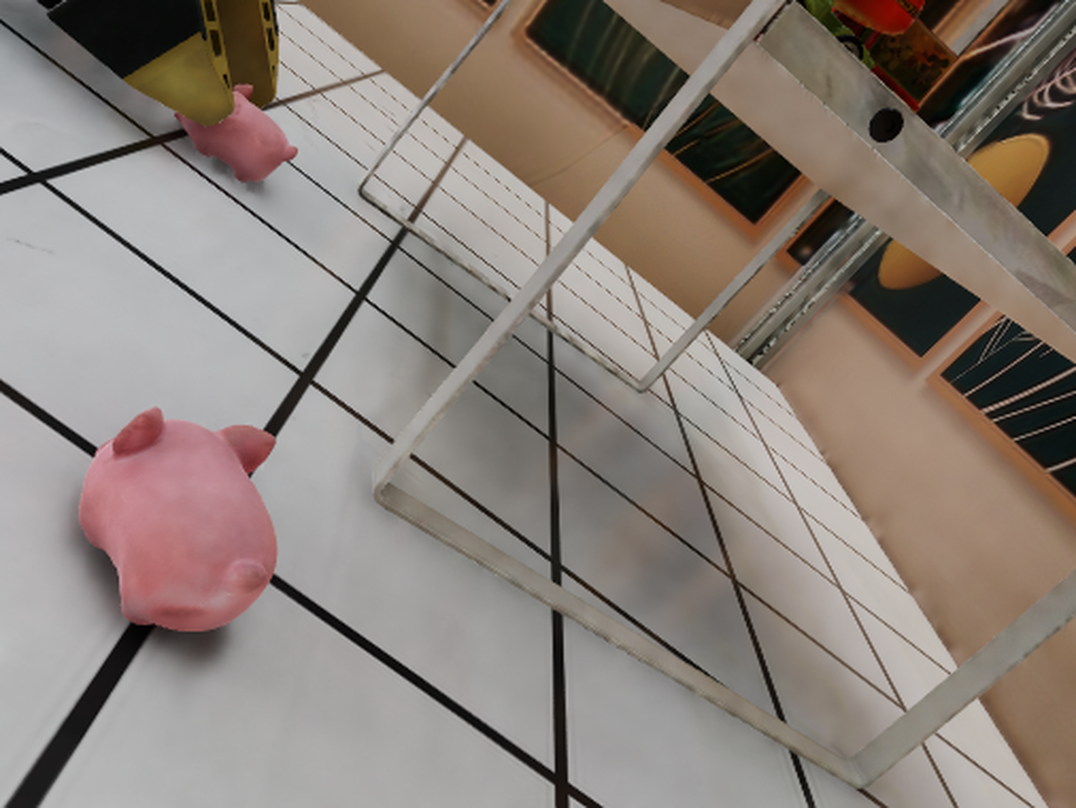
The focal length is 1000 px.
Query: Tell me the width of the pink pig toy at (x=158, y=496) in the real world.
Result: Maybe 37mm.
